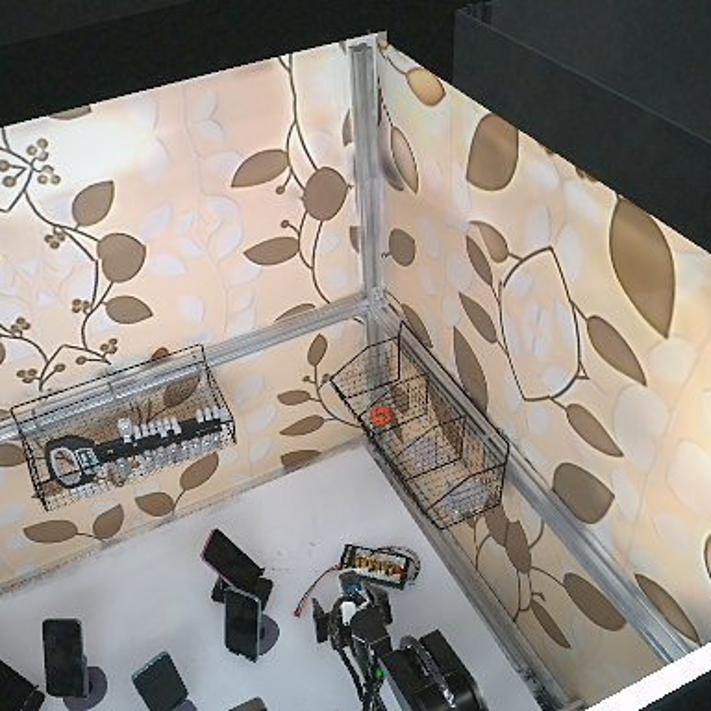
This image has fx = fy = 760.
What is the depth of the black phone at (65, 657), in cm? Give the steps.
True span ~ 6.9 cm
Opposite edges: (44, 657), (82, 657)
Apparent span = 82 - 44 = 38 px
Distance from the camera = focal length * true span / apparent span = 760 * 6.9 / 38 = 138.0 cm
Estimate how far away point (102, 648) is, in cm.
148.3
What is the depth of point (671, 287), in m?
0.80
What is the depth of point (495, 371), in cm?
121.2
